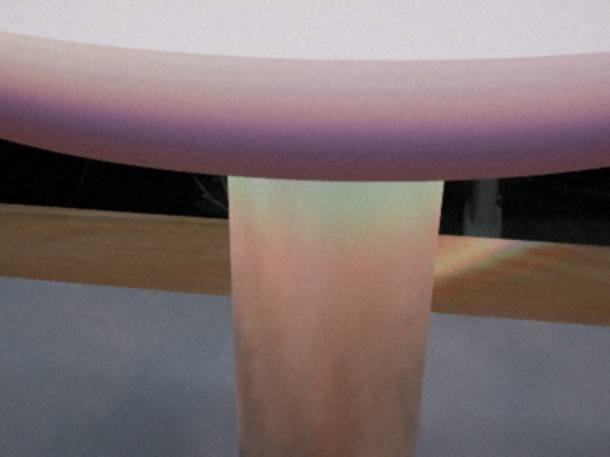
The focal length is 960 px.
Prompt: What's farther from the viewpoint: pixel <384, 207> or pixel <40, 362>?
Response: Pixel <40, 362>

Prompt: Where along the depth axis is pixel <412, 250>, counting from the camera? A rough figure will do. Say it as you would aloud.
Response: Ten centimetres

Prompt: Check whether the distance from the camera to pixel <240, 455> is below 6 centimetres. (yes/no)
Response: No

